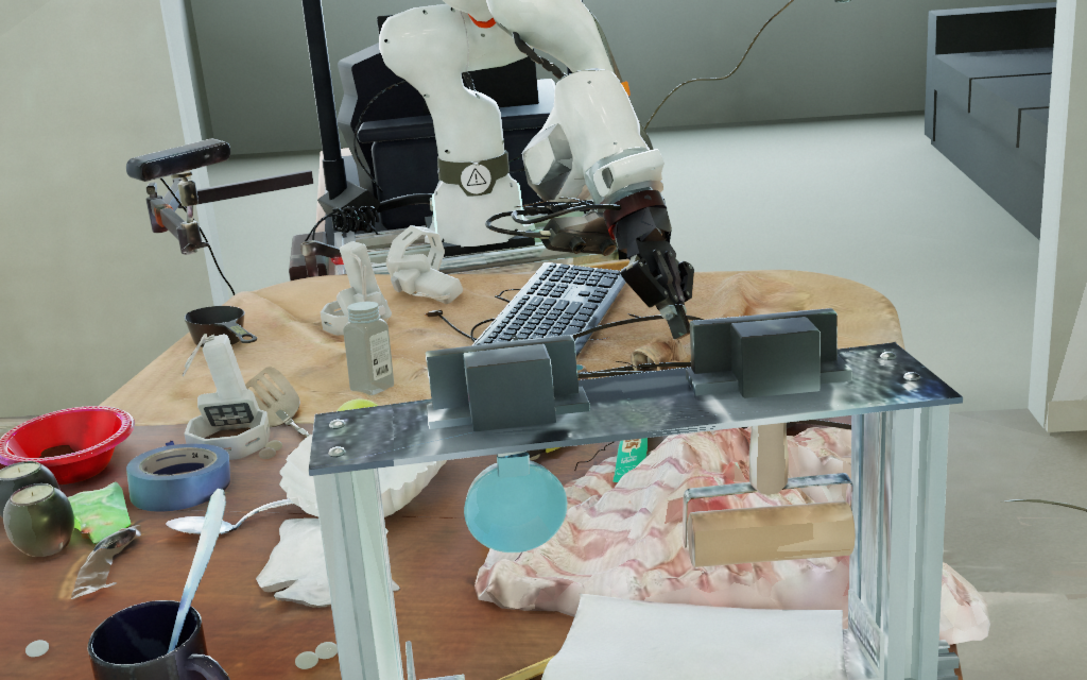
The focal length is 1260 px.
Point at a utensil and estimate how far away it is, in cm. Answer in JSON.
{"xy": [193, 579], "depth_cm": 96.6}
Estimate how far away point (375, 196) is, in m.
2.42
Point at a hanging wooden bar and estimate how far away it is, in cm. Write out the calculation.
Position in the image: (710, 541)
Edge pixels: (683, 499), (853, 486)
Apparent size = √((853 - 683)² + (499 - 486)²) = 170 px
Actual size ≈ 12.6 cm
Depth = focal length × actual size / apparent size = 1260 × 12.6 / 170 = 93.4 cm
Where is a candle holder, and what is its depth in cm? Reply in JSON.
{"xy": [33, 539], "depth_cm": 123.6}
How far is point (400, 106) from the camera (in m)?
2.36
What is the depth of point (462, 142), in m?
2.05
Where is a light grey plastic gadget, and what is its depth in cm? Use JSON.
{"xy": [229, 380], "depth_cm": 144.8}
